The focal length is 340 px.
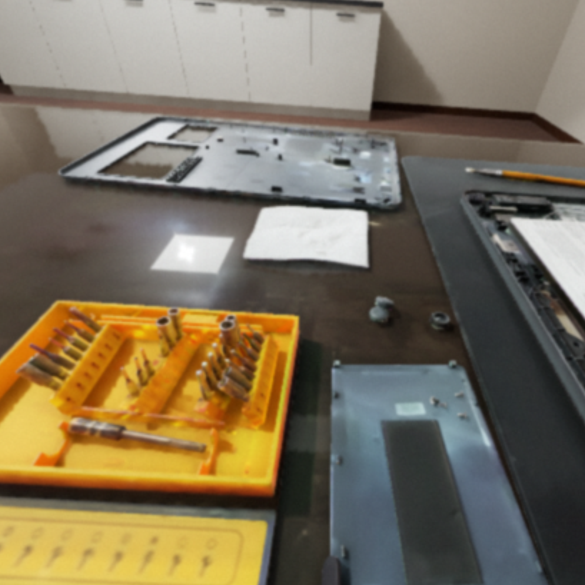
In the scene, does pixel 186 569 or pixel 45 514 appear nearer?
pixel 186 569

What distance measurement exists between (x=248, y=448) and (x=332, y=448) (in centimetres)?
4.0

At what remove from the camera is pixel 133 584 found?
0.122m

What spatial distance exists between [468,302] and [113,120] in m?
0.613

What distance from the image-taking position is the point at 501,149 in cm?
52.6

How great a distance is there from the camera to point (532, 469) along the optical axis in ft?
0.455

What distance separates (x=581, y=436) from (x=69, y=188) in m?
0.491

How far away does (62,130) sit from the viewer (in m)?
0.566

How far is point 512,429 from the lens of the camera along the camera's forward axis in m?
0.155

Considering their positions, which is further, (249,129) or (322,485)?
(249,129)

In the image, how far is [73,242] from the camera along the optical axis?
12.62 inches

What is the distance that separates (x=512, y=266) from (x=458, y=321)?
0.072 meters

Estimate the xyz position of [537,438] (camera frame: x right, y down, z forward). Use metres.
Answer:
(0.126, 0.075, 0.150)

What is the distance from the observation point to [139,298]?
0.259 meters

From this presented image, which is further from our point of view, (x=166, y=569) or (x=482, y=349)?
(x=482, y=349)

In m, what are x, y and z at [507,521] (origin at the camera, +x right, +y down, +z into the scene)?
(0.093, 0.099, 0.125)

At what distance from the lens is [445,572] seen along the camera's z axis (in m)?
0.114
